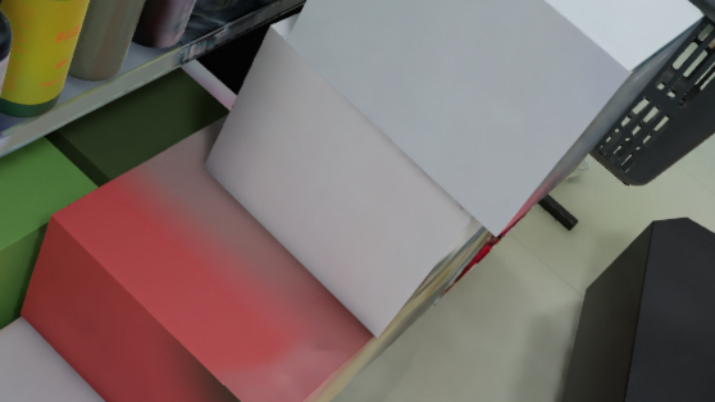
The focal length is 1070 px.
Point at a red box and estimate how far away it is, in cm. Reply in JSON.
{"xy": [169, 342], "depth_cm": 104.8}
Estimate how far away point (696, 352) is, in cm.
168.4
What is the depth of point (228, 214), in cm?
116.5
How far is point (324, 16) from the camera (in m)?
0.99
